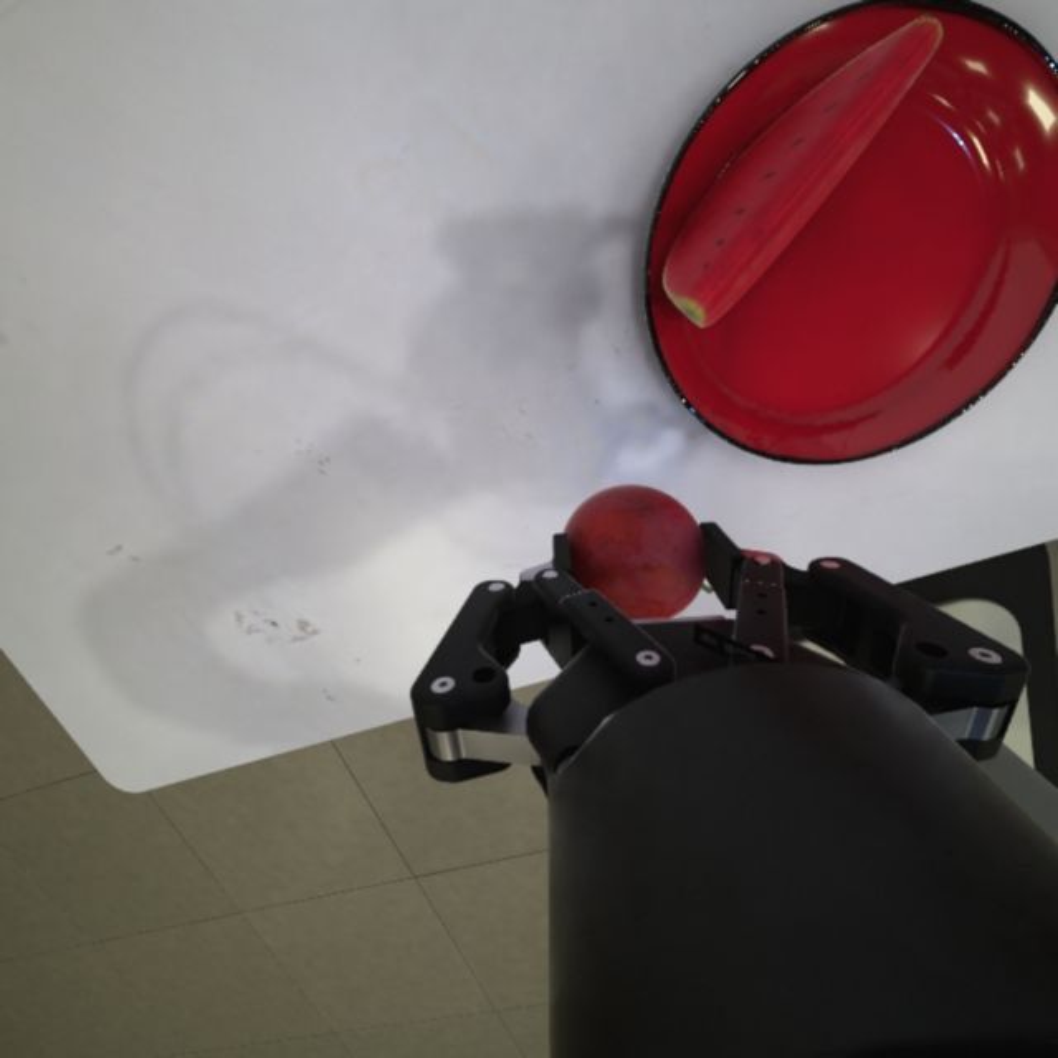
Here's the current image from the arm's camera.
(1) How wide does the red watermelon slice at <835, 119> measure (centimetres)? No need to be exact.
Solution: 5 centimetres, roughly.
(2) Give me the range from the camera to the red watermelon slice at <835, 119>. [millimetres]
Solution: Roughly 223 millimetres from the viewpoint.
